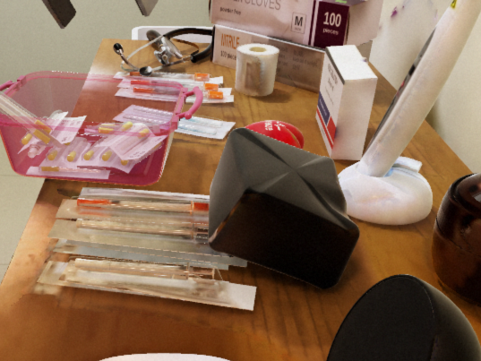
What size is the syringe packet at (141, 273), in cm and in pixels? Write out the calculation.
True span ≈ 14.3 cm
Opposite edges: (66, 262), (256, 291)
Span in pixels = √((256 - 66)² + (291 - 262)²) = 192 px
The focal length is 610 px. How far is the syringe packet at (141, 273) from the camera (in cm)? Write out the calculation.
Distance = focal length × true span / span in pixels = 610 × 14.3 / 192 = 45.4 cm
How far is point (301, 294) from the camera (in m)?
0.47
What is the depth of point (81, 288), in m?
0.47
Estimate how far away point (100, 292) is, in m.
0.47
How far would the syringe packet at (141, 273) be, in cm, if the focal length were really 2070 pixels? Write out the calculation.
Distance = focal length × true span / span in pixels = 2070 × 14.3 / 192 = 154.2 cm
